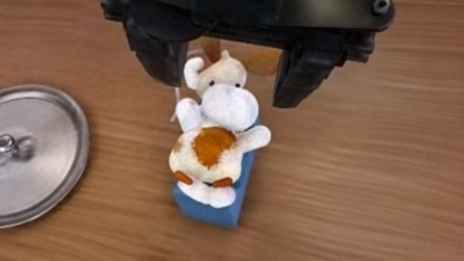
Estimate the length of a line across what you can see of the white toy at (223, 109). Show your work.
Physical size ≈ 7.5 cm
Edges: (208, 203), (232, 58)
Size in pixels = sqrt((232 - 208)^2 + (203 - 58)^2) = 147 px
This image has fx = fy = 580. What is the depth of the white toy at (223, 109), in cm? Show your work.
Distance = focal length * physical size / size in pixels = 580 * 7.5 / 147 = 29.6 cm
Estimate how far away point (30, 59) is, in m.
0.38
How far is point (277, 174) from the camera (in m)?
0.31
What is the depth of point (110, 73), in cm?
36.5
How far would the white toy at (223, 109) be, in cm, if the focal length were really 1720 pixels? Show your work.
Distance = focal length * physical size / size in pixels = 1720 * 7.5 / 147 = 87.8 cm
